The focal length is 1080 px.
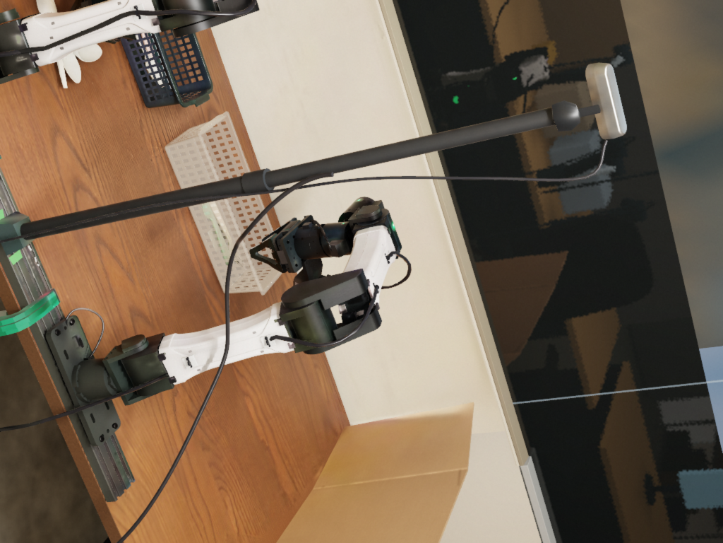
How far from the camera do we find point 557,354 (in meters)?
2.289

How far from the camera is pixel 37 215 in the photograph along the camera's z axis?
1.670 metres

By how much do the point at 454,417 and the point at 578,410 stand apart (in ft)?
0.876

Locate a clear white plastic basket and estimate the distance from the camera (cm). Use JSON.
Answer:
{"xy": [191, 166], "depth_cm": 199.1}

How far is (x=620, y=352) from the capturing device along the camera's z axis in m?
2.237

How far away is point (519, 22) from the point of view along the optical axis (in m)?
2.025

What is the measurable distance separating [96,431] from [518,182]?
0.970m

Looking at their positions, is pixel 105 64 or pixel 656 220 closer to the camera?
pixel 105 64

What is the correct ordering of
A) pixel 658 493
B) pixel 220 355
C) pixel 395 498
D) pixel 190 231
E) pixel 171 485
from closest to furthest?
pixel 220 355, pixel 171 485, pixel 190 231, pixel 395 498, pixel 658 493

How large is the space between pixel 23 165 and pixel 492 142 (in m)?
0.920

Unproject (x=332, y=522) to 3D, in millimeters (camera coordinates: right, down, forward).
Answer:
(-57, 498, 2155)

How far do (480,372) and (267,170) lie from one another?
106.7 centimetres

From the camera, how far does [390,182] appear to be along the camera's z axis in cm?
221.7

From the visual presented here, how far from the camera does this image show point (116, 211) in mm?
1482

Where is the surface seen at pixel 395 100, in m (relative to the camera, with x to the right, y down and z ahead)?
(0.066, -0.337, 2.139)

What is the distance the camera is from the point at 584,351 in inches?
89.11

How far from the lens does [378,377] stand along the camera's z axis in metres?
2.430

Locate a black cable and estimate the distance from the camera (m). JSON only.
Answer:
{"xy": [121, 540], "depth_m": 1.565}

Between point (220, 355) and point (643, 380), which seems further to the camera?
point (643, 380)
